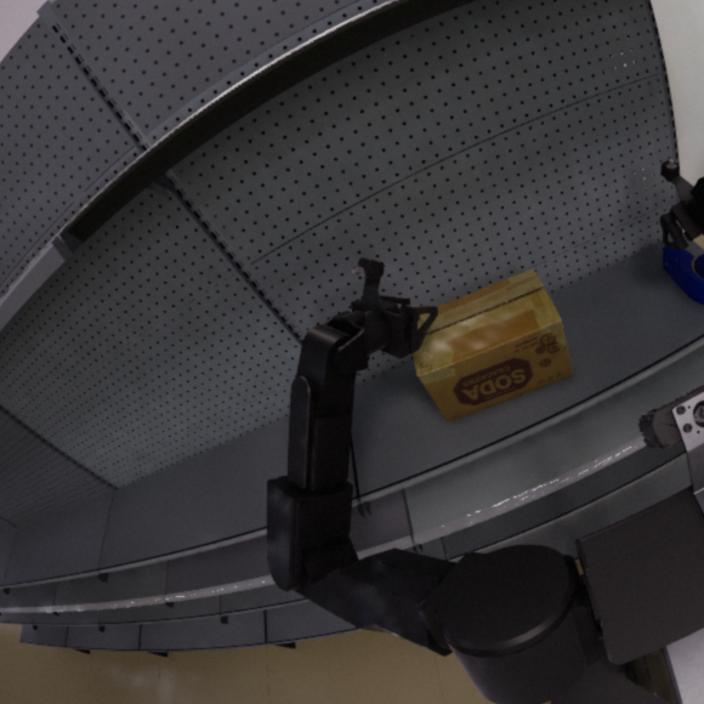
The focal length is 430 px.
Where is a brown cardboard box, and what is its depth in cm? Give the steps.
Location: (523, 328)
Opposite edges: (416, 375), (560, 319)
Apparent size = √((560 − 416)² + (375 − 319)²) = 155 px
True size ≈ 25.5 cm
Depth = focal length × true size ÷ apparent size = 430 × 25.5 ÷ 155 = 70.7 cm
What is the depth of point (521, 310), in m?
0.688
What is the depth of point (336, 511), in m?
0.555
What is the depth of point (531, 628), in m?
0.248
